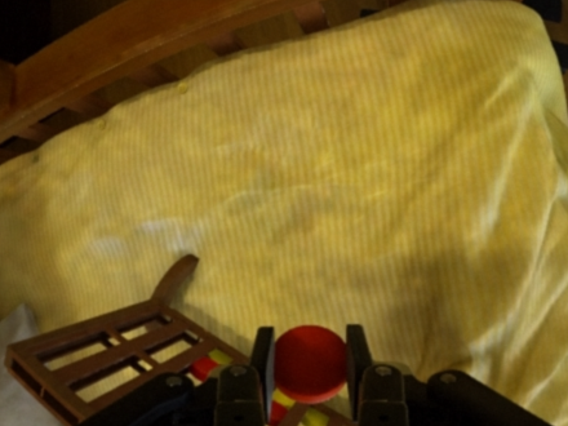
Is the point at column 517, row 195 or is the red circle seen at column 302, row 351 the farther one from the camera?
the point at column 517, row 195
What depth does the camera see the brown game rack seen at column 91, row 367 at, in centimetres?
approximately 28.4 centimetres
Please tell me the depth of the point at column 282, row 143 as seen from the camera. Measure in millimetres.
approximately 448 millimetres
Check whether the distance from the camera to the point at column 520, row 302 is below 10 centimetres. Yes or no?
no
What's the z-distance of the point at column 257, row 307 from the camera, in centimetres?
approximately 46.6 centimetres
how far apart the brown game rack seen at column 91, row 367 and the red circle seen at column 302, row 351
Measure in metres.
approximately 0.193 metres
